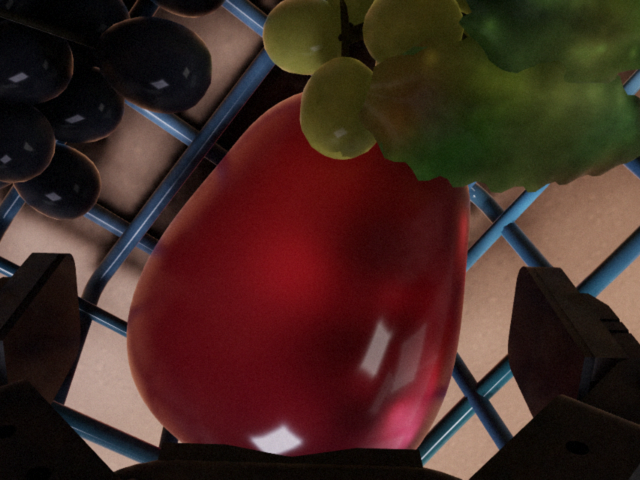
Measured from the camera, the closer of the point at (611, 286) and the point at (517, 325) is the point at (517, 325).
Of the point at (213, 329) and the point at (132, 124), the camera is farther from the point at (132, 124).
The distance between the lens and the point at (565, 83) is 5.1 in.
The depth at the point at (42, 128) is 5.7 in.
